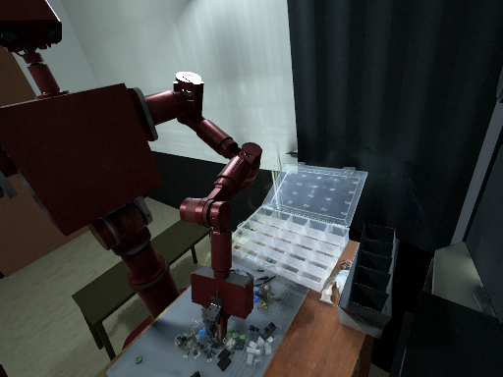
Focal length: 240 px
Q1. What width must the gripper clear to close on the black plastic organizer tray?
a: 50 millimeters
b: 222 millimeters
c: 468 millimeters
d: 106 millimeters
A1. d

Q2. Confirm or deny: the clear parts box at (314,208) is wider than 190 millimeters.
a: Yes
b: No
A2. a

